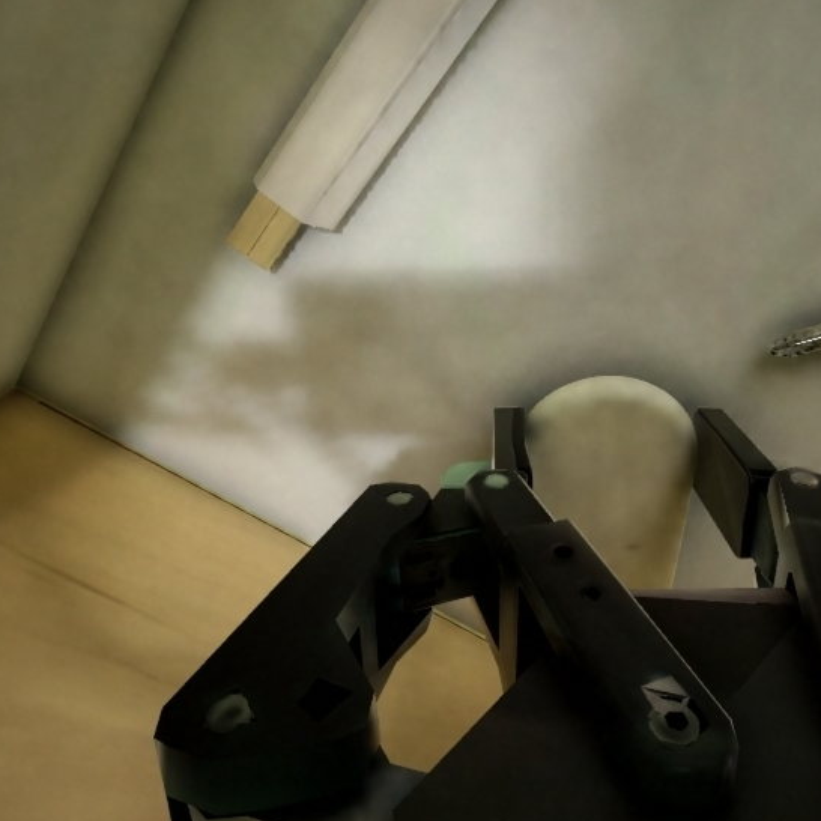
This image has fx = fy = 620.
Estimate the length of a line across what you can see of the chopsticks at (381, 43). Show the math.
Actual size ≈ 2.1 cm
Edges: (352, 22), (437, 83)
Size in pixels = √((437 - 352)² + (83 - 22)²) = 105 px
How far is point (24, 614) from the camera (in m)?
0.131
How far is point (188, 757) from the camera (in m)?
0.065
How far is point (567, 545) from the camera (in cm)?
9.2
